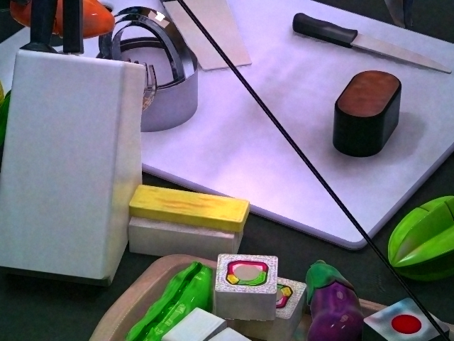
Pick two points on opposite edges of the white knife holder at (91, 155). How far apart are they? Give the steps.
Real span ≈ 13.9 cm
Edges: (58, 279), (87, 56)
Span in the image = √((87 − 58)² + (279 − 56)²) = 225 px
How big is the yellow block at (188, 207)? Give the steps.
Real span ≈ 7.7 cm
Edges: (131, 199), (247, 216)
Span in the image = √((247 − 131)² + (216 − 199)²) = 117 px
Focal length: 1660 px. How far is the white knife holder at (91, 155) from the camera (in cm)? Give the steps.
Distance from the camera = focal length × real span ÷ span in the image = 1660 × 13.9 ÷ 225 = 102.6 cm
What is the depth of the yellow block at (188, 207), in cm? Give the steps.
Distance from the camera = focal length × real span ÷ span in the image = 1660 × 7.7 ÷ 117 = 109.2 cm
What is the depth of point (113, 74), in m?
1.022
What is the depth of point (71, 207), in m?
1.028
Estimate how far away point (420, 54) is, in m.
1.294
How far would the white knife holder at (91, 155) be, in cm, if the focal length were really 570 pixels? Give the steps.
Distance from the camera = focal length × real span ÷ span in the image = 570 × 13.9 ÷ 225 = 35.2 cm
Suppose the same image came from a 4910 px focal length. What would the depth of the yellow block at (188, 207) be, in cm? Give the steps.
Distance from the camera = focal length × real span ÷ span in the image = 4910 × 7.7 ÷ 117 = 323.1 cm
